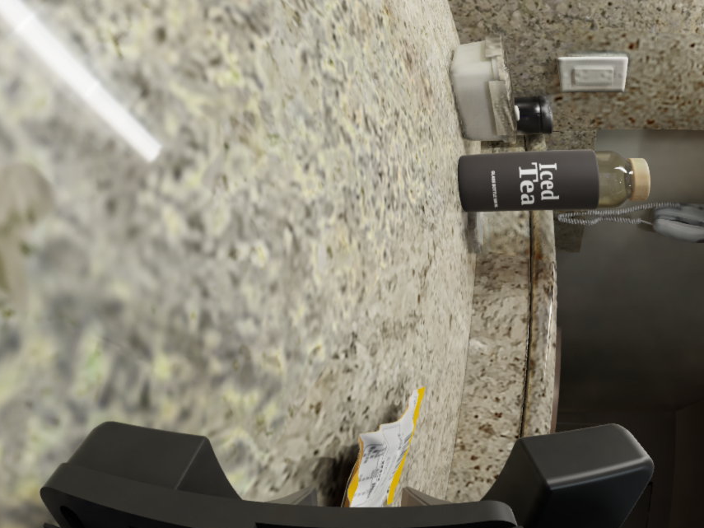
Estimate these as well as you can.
(1) Should the jaws be shifted right to match up with the bottle located at 531,179? (yes/no)
Solution: yes
(2) To get my fingers lined up with the food container located at 470,81, which way and how far do I move sideways? Roughly is fine. Write numbers in words.
Solution: right by thirteen centimetres
(3) What 3D move, in the hand's own frame, puts the fingertips on the spot at pixel 267,2? Roughly is fine. Write numbers in words.
Solution: left by three centimetres, up by nineteen centimetres, forward by four centimetres
(4) From the hand camera, give the food container located at 470,81's vertical offset from the gripper centerline. Roughly is fine. Write numbers in words.
Solution: up by twenty-two centimetres
(5) Is the gap between the fingertips and the spot at pixel 503,267 smaller than 30 centimetres? (yes/no)
Solution: no
(6) Does the TCP fall short of the food container located at 470,81 after 80 centimetres along its heading? (yes/no)
Solution: no
(7) Vertically, in the gripper's view, how far is the bottle located at 531,179 from the jaws' center line? Roughly is fine. Write numbers in words.
Solution: up by eleven centimetres
